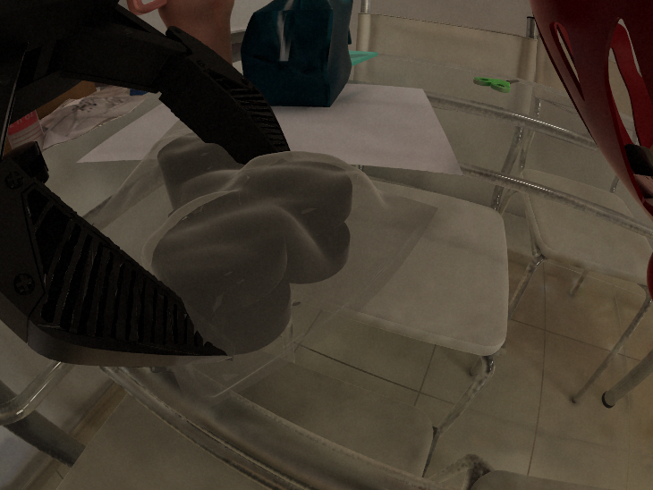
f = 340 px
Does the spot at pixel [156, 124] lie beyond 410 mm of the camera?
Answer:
No
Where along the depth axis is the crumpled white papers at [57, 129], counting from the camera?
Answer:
Approx. 267 mm
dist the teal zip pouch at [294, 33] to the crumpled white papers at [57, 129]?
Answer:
Approx. 267 mm
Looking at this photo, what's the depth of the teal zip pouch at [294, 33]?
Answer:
Approx. 240 mm
